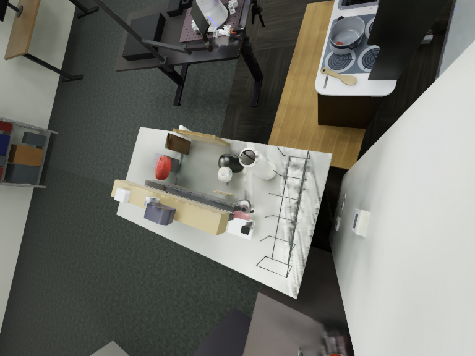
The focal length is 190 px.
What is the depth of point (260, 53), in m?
1.970
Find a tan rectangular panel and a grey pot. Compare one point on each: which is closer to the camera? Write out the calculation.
Tan rectangular panel: pixel (198, 135), depth ≈ 66.3 cm
Grey pot: pixel (351, 33), depth ≈ 80.4 cm
Depths: 66.3 < 80.4
Closer to the camera: tan rectangular panel
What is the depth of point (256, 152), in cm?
48.5
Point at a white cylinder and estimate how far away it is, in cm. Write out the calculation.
Position in the image: (263, 168)
Opposite edges: (252, 172), (263, 155)
Size in the image = √((263 - 252)² + (172 - 155)²) = 20 px
Real size ≈ 5.5 cm
Distance from the camera = focal length · real size / size in the image = 190 · 5.5 / 20 = 52.2 cm
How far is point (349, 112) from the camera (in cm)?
104.2
